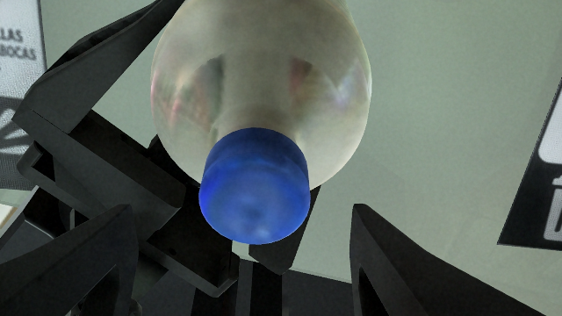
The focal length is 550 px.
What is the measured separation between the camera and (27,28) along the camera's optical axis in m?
0.308

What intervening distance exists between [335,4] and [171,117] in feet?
0.222

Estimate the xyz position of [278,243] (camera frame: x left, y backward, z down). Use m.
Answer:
(0.001, -0.233, 0.036)

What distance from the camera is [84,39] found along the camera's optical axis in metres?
0.241

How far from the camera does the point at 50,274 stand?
0.083m

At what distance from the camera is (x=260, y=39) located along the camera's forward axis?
0.531 feet

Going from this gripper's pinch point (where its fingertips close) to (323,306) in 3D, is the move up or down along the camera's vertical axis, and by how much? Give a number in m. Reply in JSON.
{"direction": "down", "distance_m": 0.292}

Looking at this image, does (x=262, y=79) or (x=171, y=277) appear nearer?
(x=262, y=79)

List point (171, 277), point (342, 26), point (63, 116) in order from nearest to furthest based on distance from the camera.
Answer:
1. point (342, 26)
2. point (63, 116)
3. point (171, 277)

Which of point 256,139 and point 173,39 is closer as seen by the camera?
point 256,139

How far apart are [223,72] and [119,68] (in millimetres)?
59

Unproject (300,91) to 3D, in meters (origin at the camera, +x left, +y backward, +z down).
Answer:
(-0.006, -0.162, -0.019)

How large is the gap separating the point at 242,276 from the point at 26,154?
92.7cm

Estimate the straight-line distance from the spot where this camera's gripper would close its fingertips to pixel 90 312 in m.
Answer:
0.037

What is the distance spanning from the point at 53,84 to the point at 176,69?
0.183 feet

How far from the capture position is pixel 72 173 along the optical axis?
0.707 ft

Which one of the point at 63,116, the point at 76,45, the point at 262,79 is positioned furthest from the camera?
the point at 76,45

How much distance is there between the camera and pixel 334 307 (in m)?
1.148

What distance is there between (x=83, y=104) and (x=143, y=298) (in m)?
1.005

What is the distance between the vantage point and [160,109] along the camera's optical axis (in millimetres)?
179

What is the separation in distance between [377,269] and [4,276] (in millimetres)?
59

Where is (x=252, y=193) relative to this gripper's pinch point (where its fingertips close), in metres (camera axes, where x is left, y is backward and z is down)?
(-0.002, -0.011, -0.007)

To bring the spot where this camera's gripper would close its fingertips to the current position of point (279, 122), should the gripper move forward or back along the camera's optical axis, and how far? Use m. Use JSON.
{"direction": "forward", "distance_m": 0.030}

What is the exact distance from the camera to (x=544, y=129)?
1.113 ft

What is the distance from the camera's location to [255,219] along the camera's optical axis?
14.1 centimetres

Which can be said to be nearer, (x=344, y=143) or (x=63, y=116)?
(x=344, y=143)

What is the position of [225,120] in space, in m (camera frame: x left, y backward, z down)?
(0.016, -0.159, -0.011)
